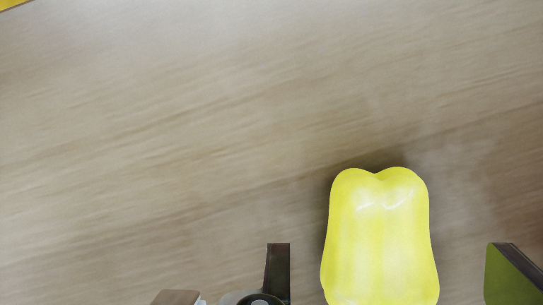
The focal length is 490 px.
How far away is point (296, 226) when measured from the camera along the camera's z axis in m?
0.22

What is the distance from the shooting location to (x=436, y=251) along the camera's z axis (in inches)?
8.66

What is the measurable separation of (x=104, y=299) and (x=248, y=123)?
4.31 inches

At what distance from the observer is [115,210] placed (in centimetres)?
22.3

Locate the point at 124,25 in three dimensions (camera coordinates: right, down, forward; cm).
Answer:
(-6.2, -5.4, 20.7)

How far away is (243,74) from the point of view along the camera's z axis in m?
0.21

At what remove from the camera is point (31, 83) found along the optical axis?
0.701 ft

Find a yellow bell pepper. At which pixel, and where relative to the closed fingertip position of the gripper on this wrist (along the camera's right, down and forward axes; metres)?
(373,220), offset (-0.001, -0.012, 0.012)

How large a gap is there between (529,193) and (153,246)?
0.17 metres

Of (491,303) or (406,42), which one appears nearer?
(491,303)

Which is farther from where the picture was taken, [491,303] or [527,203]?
[527,203]

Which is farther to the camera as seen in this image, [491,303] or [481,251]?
[481,251]

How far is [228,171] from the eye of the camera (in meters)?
0.22

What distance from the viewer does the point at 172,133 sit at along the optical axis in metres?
0.21

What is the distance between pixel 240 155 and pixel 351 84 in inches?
2.24

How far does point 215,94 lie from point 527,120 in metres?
0.13

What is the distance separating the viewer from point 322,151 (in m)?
0.21

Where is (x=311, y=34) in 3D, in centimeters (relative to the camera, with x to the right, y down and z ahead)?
(1.7, -4.9, 20.4)
